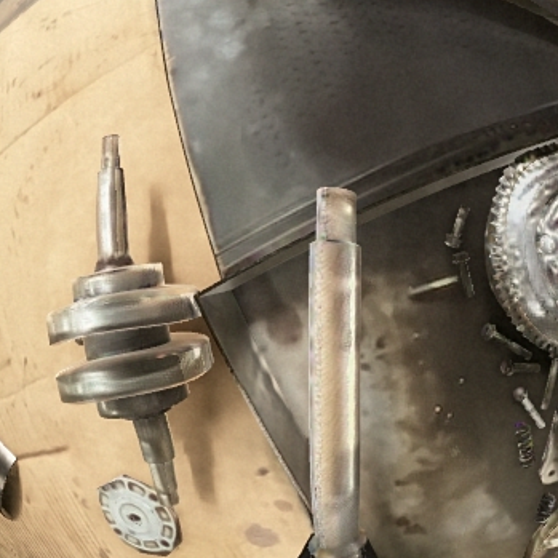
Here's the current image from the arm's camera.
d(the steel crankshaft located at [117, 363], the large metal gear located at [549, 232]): 21.0 cm
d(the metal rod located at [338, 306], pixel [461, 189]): 14.1 cm
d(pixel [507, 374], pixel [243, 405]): 16.6 cm
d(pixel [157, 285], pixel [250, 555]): 21.5 cm
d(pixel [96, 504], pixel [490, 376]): 32.9 cm
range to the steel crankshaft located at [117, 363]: 14.5 cm
